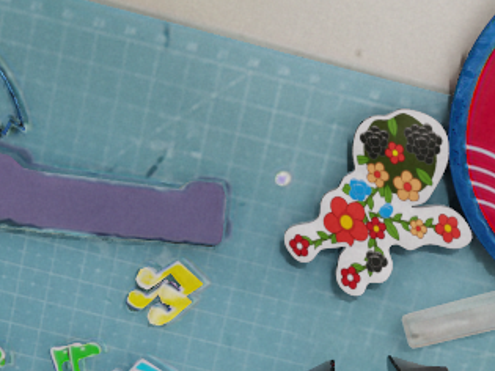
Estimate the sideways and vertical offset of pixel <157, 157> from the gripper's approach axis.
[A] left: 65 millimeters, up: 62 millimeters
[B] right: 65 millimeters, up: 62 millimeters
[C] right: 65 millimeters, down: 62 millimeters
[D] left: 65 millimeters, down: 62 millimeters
[A]
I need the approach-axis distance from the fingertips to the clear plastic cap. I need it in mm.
19 millimeters
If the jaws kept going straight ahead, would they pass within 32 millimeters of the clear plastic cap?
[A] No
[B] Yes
[A]
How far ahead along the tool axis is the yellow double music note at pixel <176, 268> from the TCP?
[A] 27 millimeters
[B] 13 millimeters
[A]
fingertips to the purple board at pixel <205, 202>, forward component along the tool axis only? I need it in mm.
27 millimeters
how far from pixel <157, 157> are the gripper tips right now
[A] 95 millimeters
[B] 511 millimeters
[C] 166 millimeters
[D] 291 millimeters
[A]
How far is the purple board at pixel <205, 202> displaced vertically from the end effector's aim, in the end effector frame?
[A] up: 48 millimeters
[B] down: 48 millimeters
[A]
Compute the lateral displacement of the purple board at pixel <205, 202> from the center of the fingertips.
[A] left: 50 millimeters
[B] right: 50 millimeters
[A]
